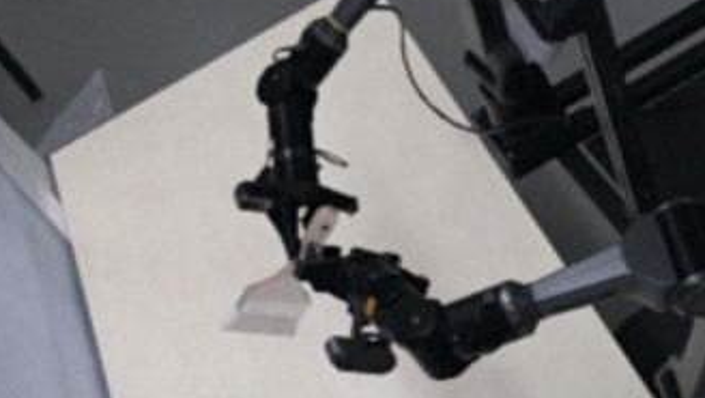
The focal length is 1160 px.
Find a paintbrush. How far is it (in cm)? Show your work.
Position in the image: (282, 315)
Opposite edges: (236, 331), (304, 290)
Apparent size = √((304 − 236)² + (331 − 290)²) = 79 px
Physical size ≈ 10.5 cm
Depth = focal length × physical size / apparent size = 1160 × 10.5 / 79 = 154.2 cm
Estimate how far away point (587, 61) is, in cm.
125.6
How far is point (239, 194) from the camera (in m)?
1.41
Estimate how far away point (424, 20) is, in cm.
307.7
